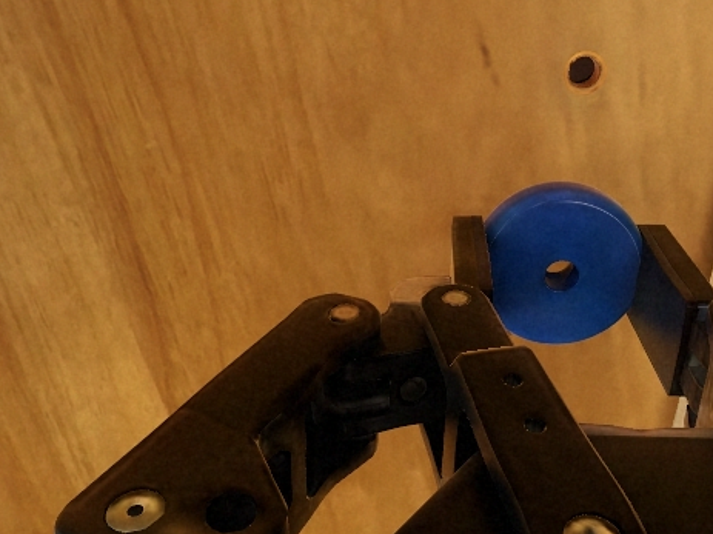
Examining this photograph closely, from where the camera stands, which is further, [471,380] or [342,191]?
[342,191]

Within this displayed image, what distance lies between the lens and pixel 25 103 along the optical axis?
209mm

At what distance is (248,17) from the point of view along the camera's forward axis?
19.3 cm

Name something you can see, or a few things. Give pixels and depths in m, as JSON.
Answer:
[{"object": "blue disk", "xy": [596, 248], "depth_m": 0.156}]

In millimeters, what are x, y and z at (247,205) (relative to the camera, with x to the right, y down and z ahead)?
(-30, -18, 216)

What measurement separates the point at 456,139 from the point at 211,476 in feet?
0.44

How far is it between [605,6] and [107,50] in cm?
12.9

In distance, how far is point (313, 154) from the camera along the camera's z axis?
20.8 centimetres

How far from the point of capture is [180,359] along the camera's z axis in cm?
24.2

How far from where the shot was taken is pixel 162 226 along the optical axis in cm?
22.2

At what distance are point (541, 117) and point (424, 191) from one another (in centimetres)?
3.8

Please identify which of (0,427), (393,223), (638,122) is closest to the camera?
(638,122)

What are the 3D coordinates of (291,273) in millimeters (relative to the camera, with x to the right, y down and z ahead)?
(-19, 2, 225)

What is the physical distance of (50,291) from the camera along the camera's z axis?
23.5 centimetres

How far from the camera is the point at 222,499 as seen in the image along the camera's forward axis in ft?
0.28

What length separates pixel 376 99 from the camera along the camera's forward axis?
0.653ft

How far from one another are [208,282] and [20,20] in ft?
0.28

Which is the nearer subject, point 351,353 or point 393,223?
point 351,353
